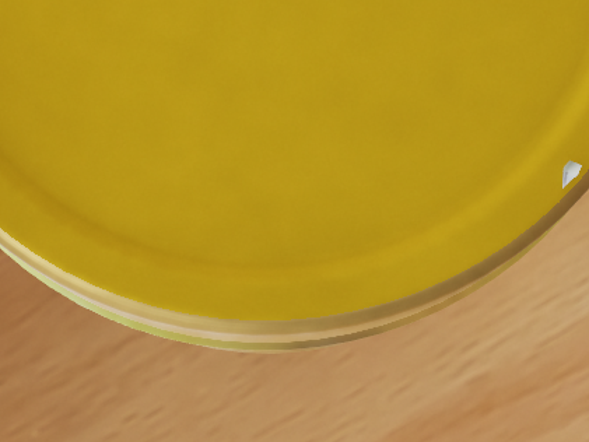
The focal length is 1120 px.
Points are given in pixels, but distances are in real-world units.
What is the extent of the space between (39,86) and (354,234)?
0.027m

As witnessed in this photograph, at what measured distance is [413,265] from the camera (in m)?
0.082

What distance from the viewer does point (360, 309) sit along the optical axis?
0.267ft

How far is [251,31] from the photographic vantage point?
0.282 ft

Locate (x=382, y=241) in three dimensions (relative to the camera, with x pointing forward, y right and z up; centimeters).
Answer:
(8.3, 0.6, -0.1)

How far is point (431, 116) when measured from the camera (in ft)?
0.279

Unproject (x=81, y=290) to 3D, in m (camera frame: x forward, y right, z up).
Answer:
(0.082, -0.016, -0.005)

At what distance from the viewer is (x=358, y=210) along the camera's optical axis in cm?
8.4

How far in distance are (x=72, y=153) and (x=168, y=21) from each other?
13 mm

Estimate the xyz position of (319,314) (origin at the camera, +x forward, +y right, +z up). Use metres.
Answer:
(0.081, 0.002, -0.007)

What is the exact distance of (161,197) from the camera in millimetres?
83

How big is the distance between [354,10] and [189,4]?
1.3 cm

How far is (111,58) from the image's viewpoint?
0.085 m

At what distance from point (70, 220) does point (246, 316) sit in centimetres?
1.5

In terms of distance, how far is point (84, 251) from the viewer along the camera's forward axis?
82 mm

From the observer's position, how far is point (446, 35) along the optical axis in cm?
8.6

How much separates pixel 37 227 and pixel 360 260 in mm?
24
